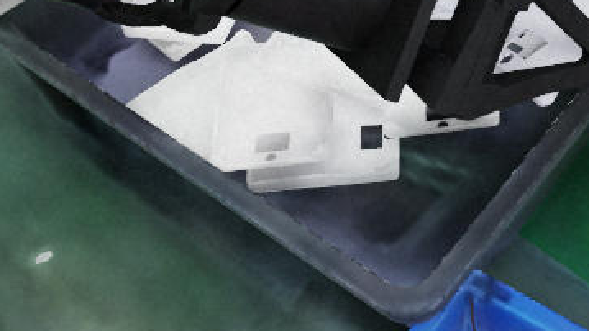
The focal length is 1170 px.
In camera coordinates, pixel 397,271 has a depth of 65.6 centimetres.
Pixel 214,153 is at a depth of 67.1 centimetres.
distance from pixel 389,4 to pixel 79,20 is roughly 38.6 centimetres
